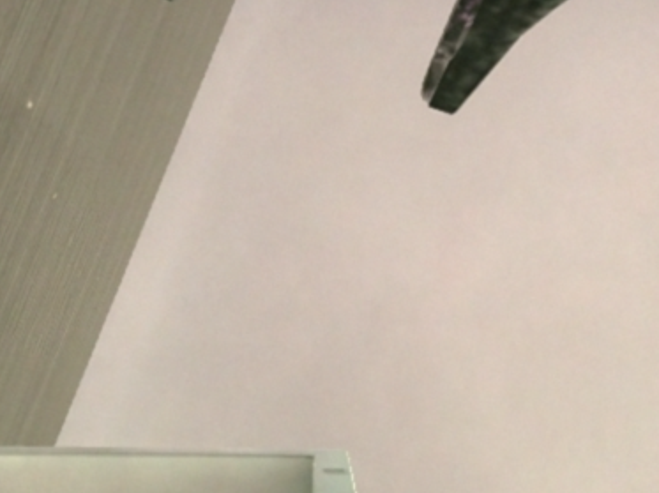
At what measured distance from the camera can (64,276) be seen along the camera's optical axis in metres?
0.512

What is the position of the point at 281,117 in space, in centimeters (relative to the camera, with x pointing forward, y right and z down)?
(62.2, -2.7, -7.2)

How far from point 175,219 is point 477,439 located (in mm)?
205

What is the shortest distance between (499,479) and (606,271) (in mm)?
122

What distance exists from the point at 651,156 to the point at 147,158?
0.263 m

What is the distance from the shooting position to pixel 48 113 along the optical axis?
45.4 cm

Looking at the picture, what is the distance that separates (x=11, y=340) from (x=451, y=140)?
0.852 feet

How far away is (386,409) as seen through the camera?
1.875ft

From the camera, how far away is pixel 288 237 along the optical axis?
0.603 meters

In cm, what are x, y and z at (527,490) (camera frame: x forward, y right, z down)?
(55.0, 10.0, 12.3)

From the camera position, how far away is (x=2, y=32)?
406 millimetres

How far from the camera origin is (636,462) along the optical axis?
546mm

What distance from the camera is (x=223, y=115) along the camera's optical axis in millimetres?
628

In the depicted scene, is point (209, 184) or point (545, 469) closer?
point (545, 469)

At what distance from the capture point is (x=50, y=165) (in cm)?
46.8

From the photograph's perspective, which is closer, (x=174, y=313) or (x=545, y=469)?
(x=545, y=469)

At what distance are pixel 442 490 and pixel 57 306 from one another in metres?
0.213

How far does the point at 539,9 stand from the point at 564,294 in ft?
1.479

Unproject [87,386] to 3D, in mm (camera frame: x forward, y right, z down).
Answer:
(599, -133, 76)

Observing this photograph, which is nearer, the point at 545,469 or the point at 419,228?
the point at 545,469

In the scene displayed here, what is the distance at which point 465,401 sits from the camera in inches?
22.29
